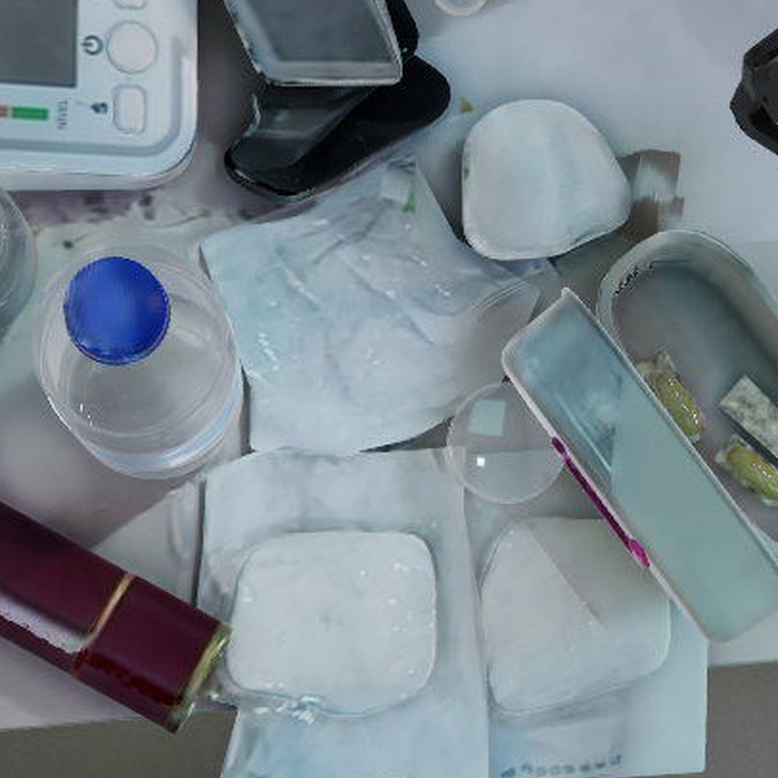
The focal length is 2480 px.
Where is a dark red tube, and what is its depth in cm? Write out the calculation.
Position in the image: (8, 550)
Edge pixels: (28, 651), (84, 548)
Size in pixels = sqrt((84 - 28)**2 + (651 - 548)**2) = 117 px
Physical size ~ 4.3 cm
Distance from the camera = focal length * physical size / size in pixels = 2480 * 4.3 / 117 = 91.1 cm
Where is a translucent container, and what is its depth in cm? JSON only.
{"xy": [669, 487], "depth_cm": 89.2}
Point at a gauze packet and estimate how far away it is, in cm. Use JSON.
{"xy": [382, 562], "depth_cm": 97.0}
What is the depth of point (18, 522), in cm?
93.5
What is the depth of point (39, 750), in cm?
166.9
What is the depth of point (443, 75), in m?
1.011
